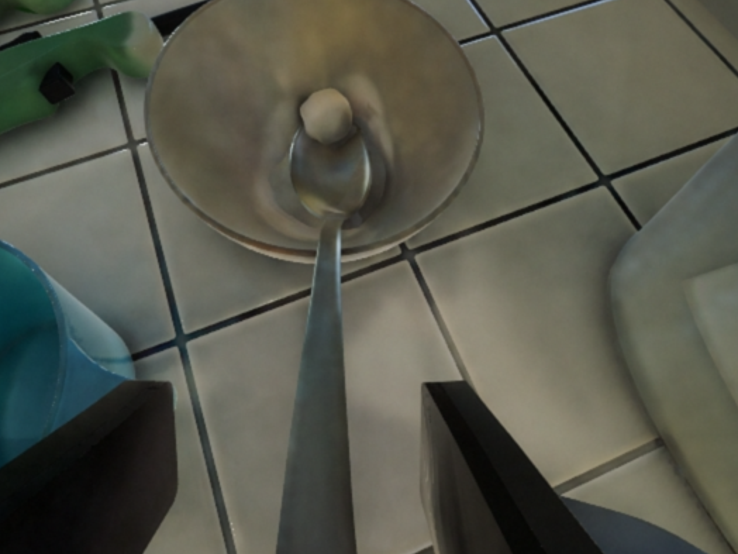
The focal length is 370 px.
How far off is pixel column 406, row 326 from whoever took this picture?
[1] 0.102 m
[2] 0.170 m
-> 2
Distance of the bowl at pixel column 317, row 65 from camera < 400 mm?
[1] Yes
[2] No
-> 1
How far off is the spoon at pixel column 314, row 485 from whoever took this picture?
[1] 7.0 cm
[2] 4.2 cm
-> 1
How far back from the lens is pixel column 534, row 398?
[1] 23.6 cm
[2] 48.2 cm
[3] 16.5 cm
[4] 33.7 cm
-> 3
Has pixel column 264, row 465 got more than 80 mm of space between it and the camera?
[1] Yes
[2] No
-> 1
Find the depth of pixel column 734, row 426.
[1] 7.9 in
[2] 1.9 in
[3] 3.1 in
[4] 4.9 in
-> 4
